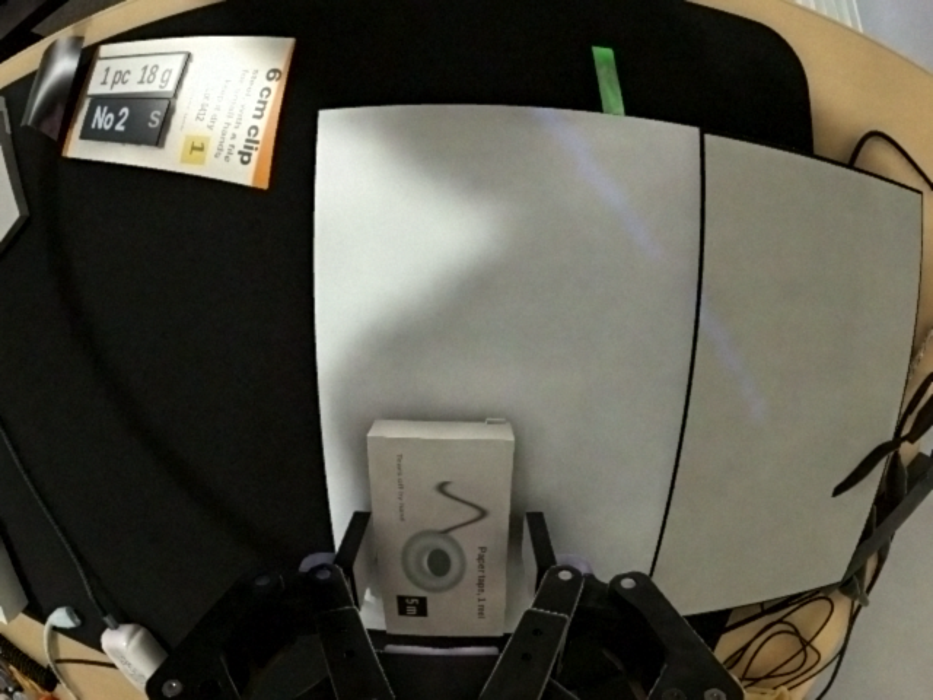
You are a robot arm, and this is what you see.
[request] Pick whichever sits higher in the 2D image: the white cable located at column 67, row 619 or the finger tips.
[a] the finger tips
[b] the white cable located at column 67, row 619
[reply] [a] the finger tips
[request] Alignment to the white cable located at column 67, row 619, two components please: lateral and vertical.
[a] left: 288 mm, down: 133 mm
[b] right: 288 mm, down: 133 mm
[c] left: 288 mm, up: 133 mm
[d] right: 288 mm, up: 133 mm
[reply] [a] left: 288 mm, down: 133 mm
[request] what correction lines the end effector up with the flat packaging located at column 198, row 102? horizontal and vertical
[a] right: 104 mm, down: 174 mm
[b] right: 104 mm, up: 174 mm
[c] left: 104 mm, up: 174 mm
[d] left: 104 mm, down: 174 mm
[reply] [c] left: 104 mm, up: 174 mm
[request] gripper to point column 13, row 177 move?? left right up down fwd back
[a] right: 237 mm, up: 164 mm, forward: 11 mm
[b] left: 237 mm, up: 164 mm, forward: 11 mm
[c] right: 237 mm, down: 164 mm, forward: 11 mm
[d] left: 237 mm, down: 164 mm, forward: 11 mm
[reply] [b] left: 237 mm, up: 164 mm, forward: 11 mm
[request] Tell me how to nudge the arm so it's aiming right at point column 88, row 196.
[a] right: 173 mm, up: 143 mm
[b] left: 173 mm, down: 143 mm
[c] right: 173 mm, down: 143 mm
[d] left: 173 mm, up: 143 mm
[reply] [d] left: 173 mm, up: 143 mm
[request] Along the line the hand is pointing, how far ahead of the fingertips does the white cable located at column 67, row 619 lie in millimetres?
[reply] 7 mm
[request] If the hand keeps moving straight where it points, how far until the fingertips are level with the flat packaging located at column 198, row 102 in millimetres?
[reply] 12 mm
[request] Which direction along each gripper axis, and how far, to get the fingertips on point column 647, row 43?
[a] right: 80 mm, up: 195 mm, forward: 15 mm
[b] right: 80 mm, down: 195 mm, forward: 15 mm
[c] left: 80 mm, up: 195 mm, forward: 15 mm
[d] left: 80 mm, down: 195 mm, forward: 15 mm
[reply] [a] right: 80 mm, up: 195 mm, forward: 15 mm
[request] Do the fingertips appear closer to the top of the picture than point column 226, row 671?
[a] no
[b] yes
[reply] [b] yes
